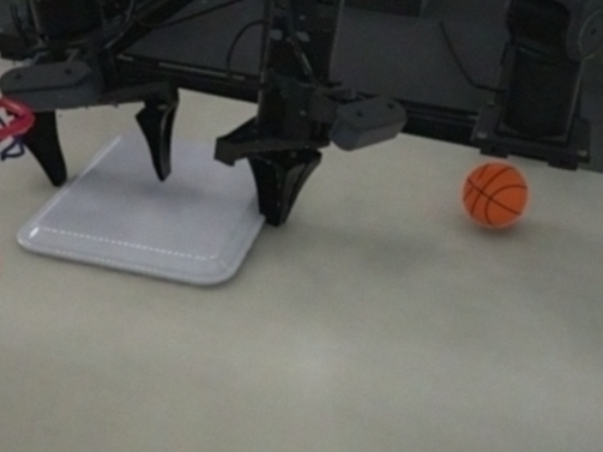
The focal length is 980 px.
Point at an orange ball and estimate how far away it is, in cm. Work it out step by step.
Pixel: (504, 184)
Endpoints: (472, 218), (518, 171)
Apparent size = √((518 − 472)² + (218 − 171)²) = 66 px
Actual size ≈ 5.9 cm
Depth = focal length × actual size ÷ apparent size = 980 × 5.9 ÷ 66 = 87.6 cm
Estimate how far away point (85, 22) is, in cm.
81.6
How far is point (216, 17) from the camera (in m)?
1.458
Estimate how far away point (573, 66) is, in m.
1.005
